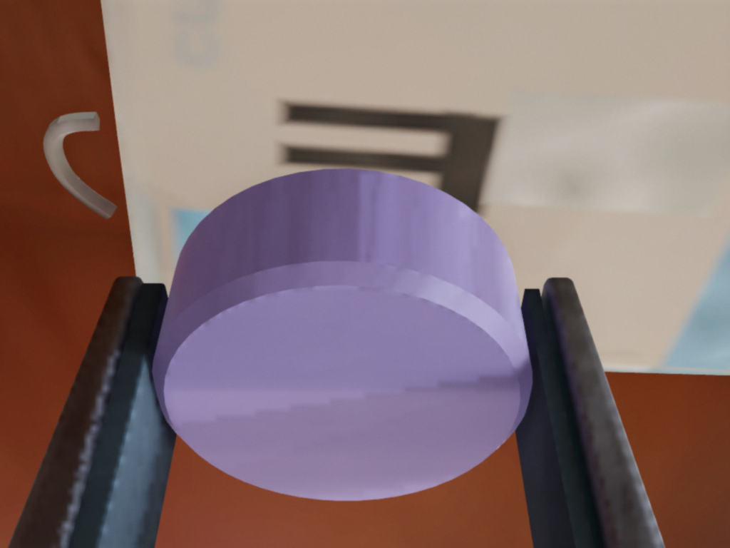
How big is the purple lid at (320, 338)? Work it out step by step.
True size ~ 4.7 cm
Edges: (152, 369), (519, 303)
Size in pixels = sqrt((519 - 152)**2 + (369 - 303)**2) = 373 px
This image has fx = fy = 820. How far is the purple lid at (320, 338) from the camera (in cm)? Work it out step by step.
Depth = focal length * true size / size in pixels = 820 * 4.7 / 373 = 10.3 cm
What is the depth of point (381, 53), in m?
0.108
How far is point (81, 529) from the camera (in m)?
0.086
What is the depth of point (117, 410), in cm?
9.7
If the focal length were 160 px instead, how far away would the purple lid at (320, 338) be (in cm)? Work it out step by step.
Depth = focal length * true size / size in pixels = 160 * 4.7 / 373 = 2.0 cm
